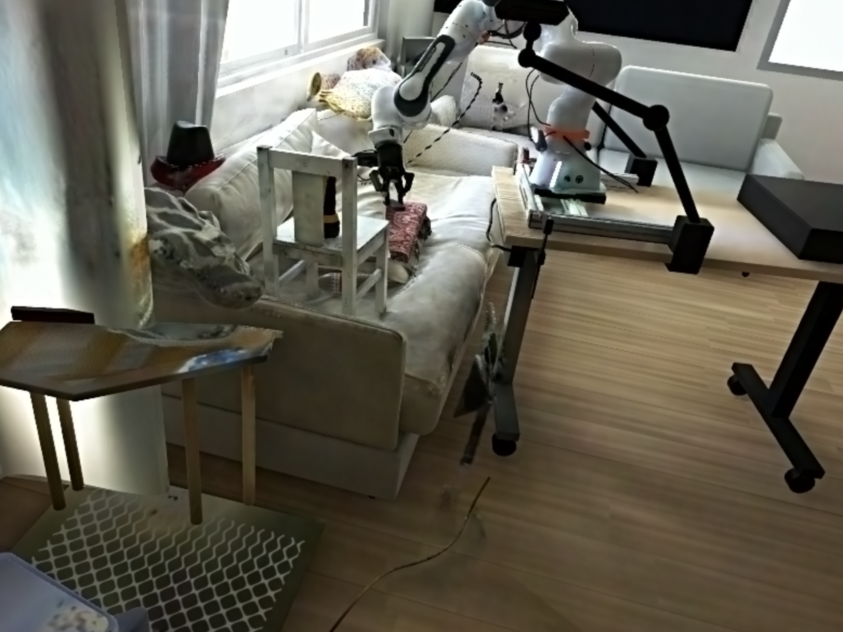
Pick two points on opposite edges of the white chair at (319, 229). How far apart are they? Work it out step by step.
Actual size ≈ 36.7 cm
Endpoints: (263, 233), (389, 226)
Size in pixels = sqrt((389 - 263)^2 + (233 - 226)^2) = 126 px
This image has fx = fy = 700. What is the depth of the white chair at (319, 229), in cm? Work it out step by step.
Distance = focal length * actual size / size in pixels = 700 * 36.7 / 126 = 203.9 cm
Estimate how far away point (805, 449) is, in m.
2.243
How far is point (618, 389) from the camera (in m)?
2.651
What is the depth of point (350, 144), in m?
2.938
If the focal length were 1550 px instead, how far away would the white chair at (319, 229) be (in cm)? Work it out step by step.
Distance = focal length * actual size / size in pixels = 1550 * 36.7 / 126 = 451.5 cm
